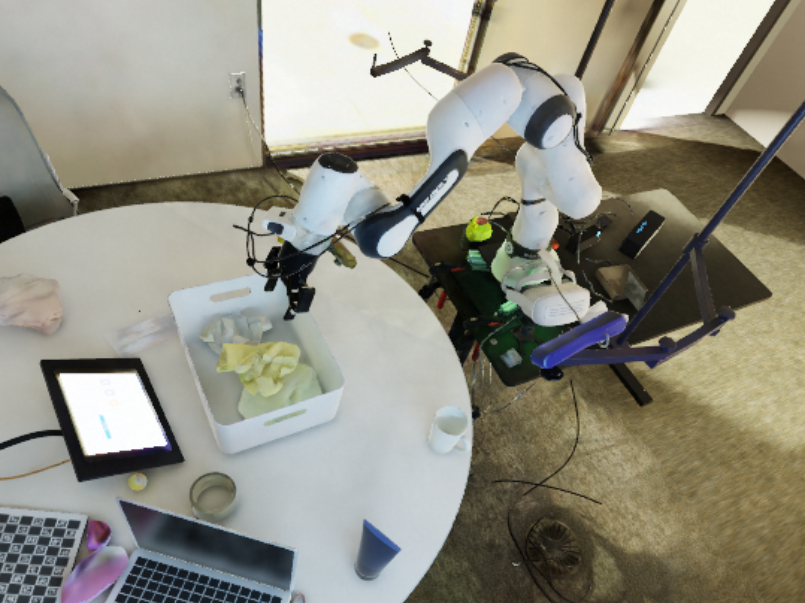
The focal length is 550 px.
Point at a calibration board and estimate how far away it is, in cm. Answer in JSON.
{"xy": [38, 551], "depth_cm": 103.4}
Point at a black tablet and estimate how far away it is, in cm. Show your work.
Position in the image: (85, 397)
Edges: (60, 428), (156, 396)
Size in the image = √((156 - 60)² + (428 - 396)²) = 101 px
Physical size ≈ 21.6 cm
Depth = focal length × physical size / size in the image = 550 × 21.6 / 101 = 117.6 cm
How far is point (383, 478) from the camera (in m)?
1.266
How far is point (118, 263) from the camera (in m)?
1.471
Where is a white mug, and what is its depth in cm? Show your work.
Position in the image: (441, 435)
Edges: (447, 406), (450, 450)
Size in the image = √((450 - 447)² + (450 - 406)²) = 44 px
Physical size ≈ 10.7 cm
Depth = focal length × physical size / size in the image = 550 × 10.7 / 44 = 133.8 cm
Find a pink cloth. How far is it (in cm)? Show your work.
Position in the image: (20, 291)
Edges: (9, 323), (17, 276)
Size in the image = √((17 - 9)² + (323 - 276)²) = 48 px
Physical size ≈ 11.1 cm
Depth = focal length × physical size / size in the image = 550 × 11.1 / 48 = 127.2 cm
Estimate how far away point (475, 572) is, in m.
1.918
